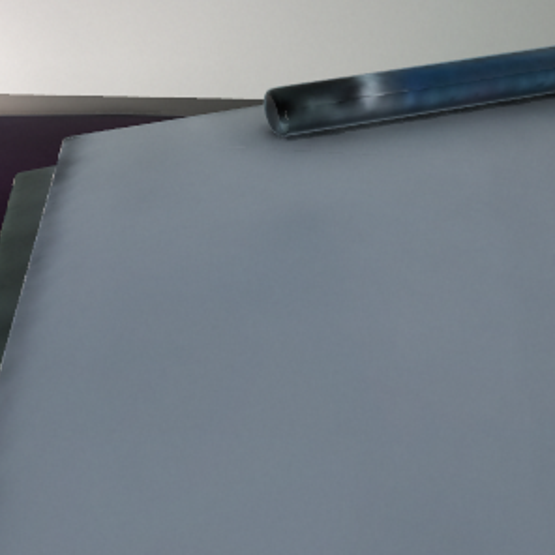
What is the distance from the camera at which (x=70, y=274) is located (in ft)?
0.165

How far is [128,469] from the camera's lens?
0.110 ft

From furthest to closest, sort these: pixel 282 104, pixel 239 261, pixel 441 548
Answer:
pixel 282 104 > pixel 239 261 > pixel 441 548

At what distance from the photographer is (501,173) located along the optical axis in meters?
0.063

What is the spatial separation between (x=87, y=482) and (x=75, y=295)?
0.78 inches

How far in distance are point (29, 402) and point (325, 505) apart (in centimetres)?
2.2

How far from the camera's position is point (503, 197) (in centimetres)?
5.8

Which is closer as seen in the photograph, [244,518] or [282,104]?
[244,518]

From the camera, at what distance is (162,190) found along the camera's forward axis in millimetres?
64

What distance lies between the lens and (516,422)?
3.5cm

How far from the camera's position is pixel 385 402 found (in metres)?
0.036

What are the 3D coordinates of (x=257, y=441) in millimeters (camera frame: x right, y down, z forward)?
(-1, 10, 35)

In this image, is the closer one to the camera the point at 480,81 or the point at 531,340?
the point at 531,340

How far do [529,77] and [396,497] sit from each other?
74 mm

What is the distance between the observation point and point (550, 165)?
0.210 feet

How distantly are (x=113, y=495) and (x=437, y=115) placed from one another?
72 millimetres

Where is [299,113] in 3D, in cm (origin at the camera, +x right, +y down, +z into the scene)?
(0.3, -2.4, 7.2)
